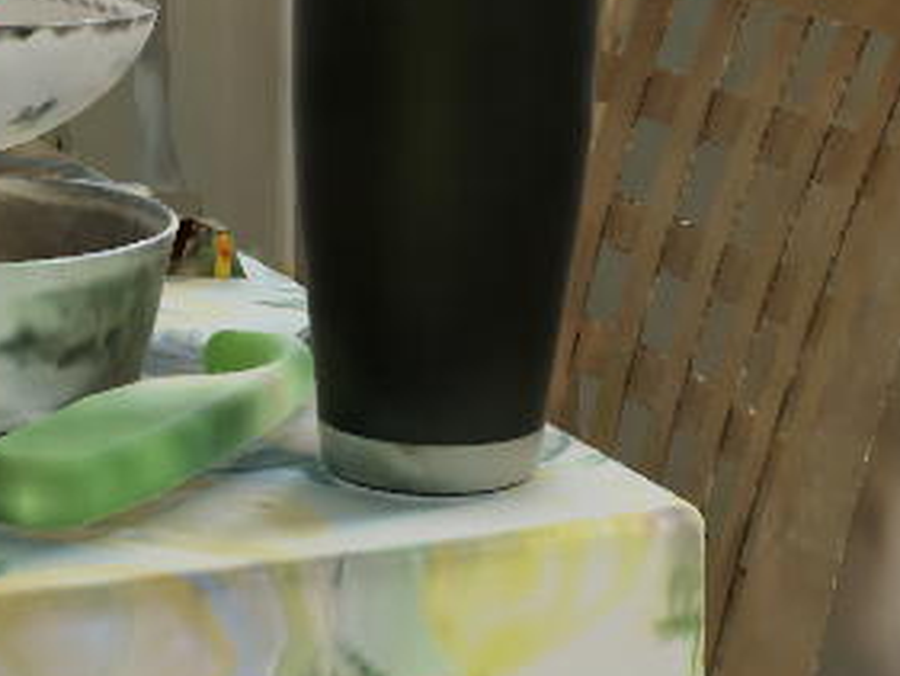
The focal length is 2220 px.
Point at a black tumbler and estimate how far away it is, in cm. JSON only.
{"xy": [462, 241], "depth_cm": 62.2}
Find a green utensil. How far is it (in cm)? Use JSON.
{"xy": [68, 469], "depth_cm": 60.0}
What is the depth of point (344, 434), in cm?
65.7
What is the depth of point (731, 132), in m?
1.058
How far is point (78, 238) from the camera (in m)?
0.787
